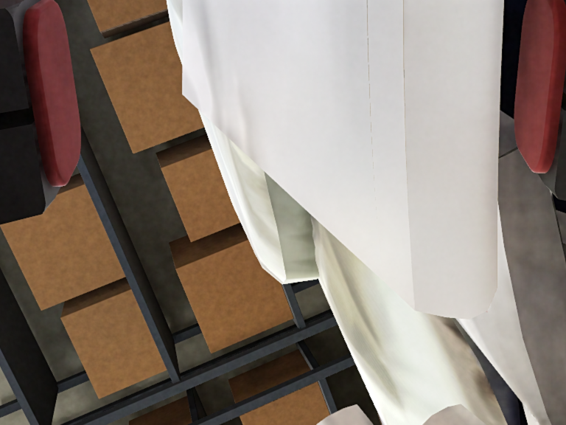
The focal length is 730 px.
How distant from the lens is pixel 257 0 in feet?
0.712

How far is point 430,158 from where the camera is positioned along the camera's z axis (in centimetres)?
13.6

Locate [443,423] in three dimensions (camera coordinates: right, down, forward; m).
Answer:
(0.062, 0.081, 0.280)

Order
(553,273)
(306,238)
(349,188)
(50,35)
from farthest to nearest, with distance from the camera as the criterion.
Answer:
(306,238) > (553,273) > (349,188) > (50,35)

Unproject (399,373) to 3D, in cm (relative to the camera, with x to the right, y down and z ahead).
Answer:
(7.2, 9.9, 44.9)

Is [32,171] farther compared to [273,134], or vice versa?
[273,134]

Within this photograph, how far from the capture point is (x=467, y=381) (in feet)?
1.369

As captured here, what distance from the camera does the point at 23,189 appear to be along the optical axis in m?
0.136

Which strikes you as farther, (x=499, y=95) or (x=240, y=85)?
(x=240, y=85)

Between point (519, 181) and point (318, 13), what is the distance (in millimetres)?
85

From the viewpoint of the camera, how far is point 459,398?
17.18 inches

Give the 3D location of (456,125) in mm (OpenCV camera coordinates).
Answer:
(31, -16, 129)

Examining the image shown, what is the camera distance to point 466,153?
13.0 cm

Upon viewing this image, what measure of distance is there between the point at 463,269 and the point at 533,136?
0.031m

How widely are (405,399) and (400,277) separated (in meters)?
0.339

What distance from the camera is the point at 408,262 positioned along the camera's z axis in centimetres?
15.0

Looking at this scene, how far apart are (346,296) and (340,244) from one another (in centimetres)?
4.6

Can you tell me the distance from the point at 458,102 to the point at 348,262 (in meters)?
0.272

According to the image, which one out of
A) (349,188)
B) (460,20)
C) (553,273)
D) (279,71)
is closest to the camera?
(460,20)

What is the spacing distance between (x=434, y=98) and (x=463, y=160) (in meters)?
0.012

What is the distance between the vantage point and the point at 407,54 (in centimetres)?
13.1

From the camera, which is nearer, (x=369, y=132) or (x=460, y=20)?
(x=460, y=20)

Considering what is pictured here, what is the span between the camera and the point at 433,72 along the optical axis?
0.421 feet
